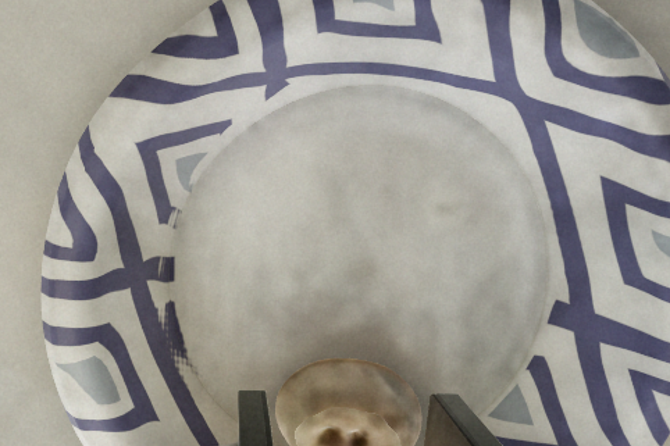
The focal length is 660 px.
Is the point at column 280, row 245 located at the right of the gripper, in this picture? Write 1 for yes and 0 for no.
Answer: 0
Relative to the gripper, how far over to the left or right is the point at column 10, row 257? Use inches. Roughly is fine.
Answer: Approximately 3 inches to the left.
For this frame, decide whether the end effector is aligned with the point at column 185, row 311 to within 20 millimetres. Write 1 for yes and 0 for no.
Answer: 0
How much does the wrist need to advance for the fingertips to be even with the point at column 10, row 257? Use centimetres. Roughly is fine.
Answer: Something like 2 centimetres.
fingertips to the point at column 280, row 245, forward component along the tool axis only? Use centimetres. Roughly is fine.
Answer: The point at column 280, row 245 is 2 centimetres ahead.
